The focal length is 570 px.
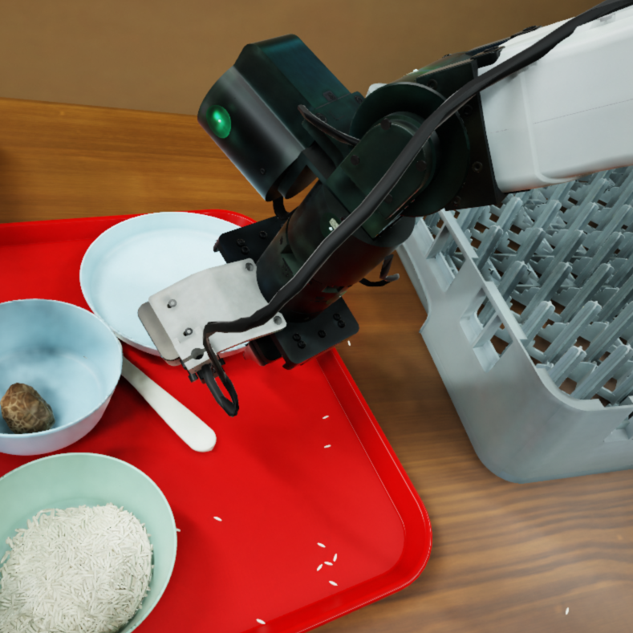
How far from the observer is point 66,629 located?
0.310 metres

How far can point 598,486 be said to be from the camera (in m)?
0.499

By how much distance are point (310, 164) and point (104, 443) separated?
0.835ft

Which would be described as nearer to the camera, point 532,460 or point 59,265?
point 532,460

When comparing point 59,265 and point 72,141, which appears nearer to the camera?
point 59,265

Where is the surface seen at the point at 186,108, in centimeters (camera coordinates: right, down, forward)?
(-17.0, -27.0, 76.1)

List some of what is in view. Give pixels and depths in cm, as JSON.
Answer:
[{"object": "brown food scrap", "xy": [29, 408], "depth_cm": 38.8}, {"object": "white rice", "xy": [83, 545], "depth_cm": 34.3}, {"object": "gray dishwasher rack", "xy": [500, 389], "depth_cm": 46.6}]

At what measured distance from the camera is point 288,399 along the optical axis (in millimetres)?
478

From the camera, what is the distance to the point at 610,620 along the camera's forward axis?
0.414 metres

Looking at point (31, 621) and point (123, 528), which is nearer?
point (31, 621)

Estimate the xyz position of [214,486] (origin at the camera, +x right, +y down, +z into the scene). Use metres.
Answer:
(-0.074, 0.123, 0.408)

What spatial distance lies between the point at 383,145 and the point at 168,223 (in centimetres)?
38.0

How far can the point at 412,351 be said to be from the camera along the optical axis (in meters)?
0.560

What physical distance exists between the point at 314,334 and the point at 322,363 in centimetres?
12.9

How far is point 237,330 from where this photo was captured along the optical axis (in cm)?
22.4

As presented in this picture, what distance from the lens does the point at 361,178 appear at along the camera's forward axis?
10.01 inches

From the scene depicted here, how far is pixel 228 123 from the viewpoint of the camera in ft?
1.006

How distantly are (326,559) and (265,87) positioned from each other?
0.990 feet
